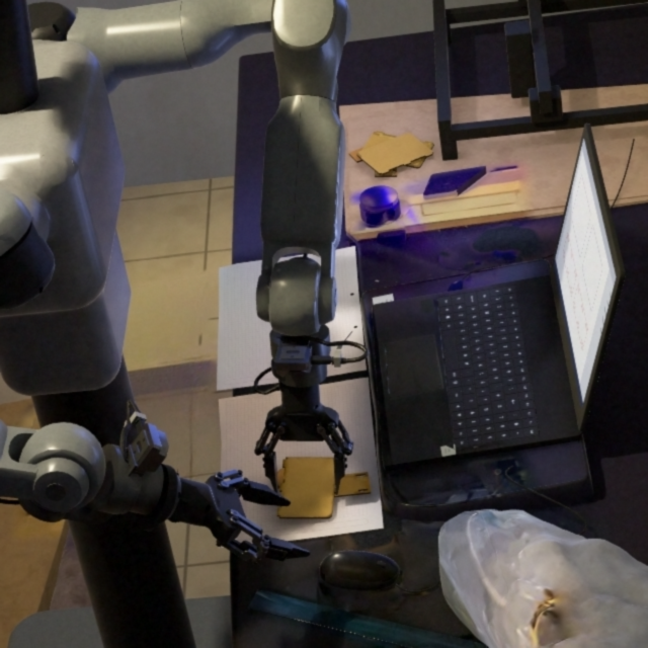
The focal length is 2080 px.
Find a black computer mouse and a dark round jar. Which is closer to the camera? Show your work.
Black computer mouse: pixel (338, 570), depth ≈ 258.1 cm
Dark round jar: pixel (375, 198), depth ≈ 317.4 cm
Depths: 258.1 < 317.4
Answer: black computer mouse
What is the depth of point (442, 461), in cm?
270.7
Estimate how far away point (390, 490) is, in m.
2.688
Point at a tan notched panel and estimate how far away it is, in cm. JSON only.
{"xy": [387, 152], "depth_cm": 331.2}
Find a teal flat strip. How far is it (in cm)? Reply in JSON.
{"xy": [391, 629], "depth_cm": 251.8}
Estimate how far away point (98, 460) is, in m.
2.269
